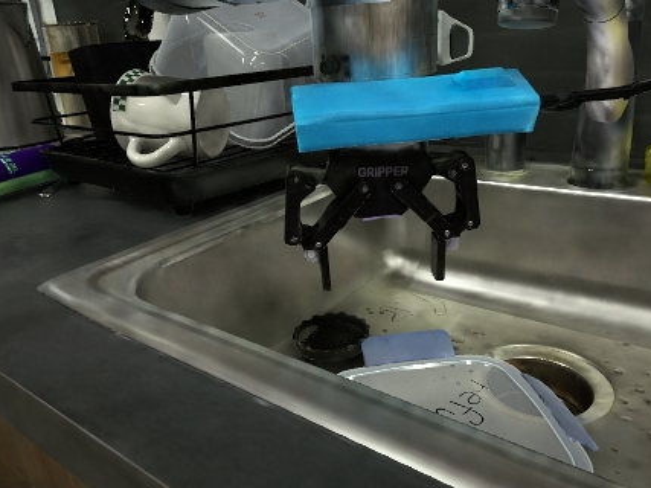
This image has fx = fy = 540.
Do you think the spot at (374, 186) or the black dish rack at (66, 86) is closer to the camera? Pretty sure it's the spot at (374, 186).
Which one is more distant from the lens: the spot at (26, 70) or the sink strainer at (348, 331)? The spot at (26, 70) is the more distant one.
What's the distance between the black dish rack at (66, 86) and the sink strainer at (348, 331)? They're about 36.4 cm apart.
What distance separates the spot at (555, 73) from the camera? About 63.9 cm from the camera.
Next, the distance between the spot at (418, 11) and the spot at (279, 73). Around 22.4 cm, point to point.
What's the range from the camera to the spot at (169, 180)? About 48.6 cm.
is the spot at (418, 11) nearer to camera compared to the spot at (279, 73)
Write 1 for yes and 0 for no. 1
